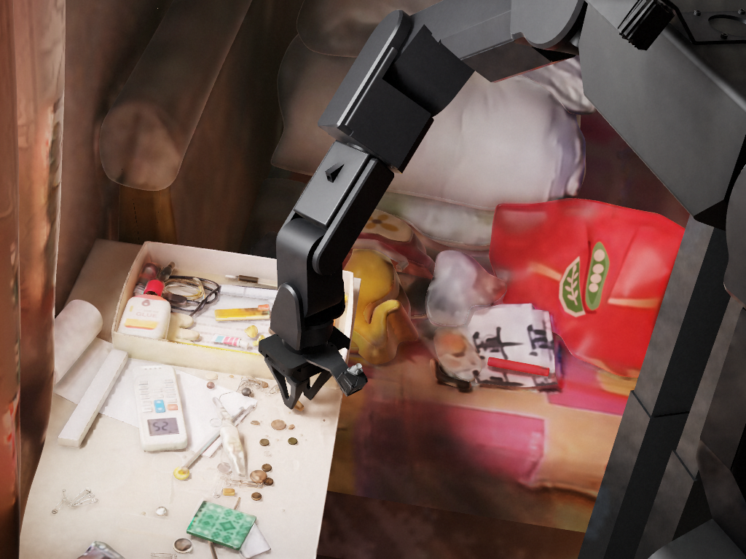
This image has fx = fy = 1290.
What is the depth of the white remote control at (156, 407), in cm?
160.5
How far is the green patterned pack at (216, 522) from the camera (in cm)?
151.6
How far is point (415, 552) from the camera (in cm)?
236.9
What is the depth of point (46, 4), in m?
0.982
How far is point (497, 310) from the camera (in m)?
2.355
